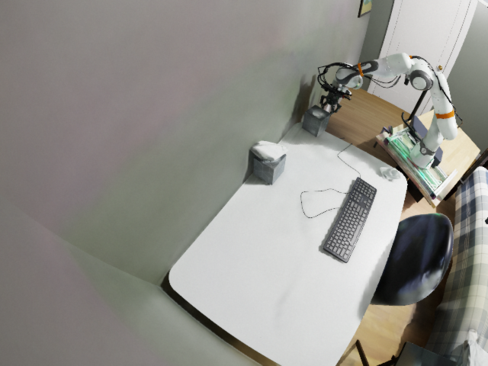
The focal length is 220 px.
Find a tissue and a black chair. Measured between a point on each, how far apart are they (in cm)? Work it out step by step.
Tissue: at (262, 148), depth ≈ 96.5 cm
Black chair: at (412, 277), depth ≈ 63.9 cm
Difference across the image ≈ 78.3 cm
Depth difference = 96.5 - 63.9 = 32.6 cm
Total distance = √(difference across the image² + depth difference²) = √(78.3² + 32.6²) = 84.8 cm
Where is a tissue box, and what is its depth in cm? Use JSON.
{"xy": [316, 124], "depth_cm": 121.6}
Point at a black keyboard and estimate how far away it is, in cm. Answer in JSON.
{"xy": [361, 200], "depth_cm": 100.7}
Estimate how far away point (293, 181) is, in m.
1.103
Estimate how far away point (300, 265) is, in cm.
86.8
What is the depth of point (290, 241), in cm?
93.1
